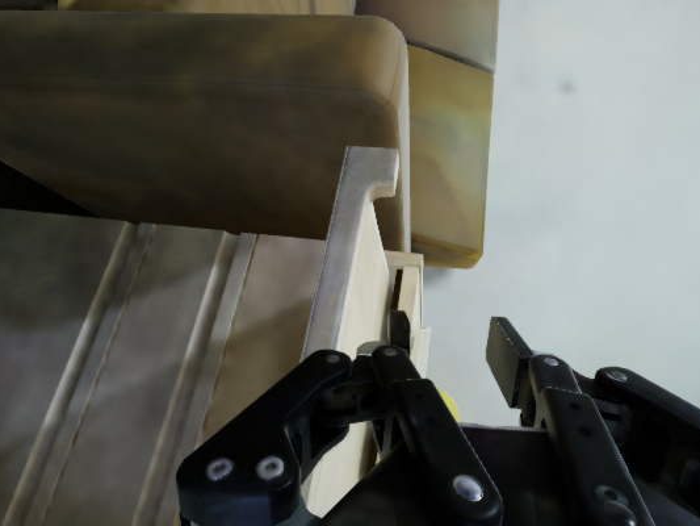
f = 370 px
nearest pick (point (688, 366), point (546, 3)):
Point (688, 366)
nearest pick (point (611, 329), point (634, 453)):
Point (634, 453)
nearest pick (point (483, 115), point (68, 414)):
Point (68, 414)
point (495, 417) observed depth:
39.6 inches
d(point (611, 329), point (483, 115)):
28.3 inches
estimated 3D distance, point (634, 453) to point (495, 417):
40.3 inches
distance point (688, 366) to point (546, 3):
56.9 inches
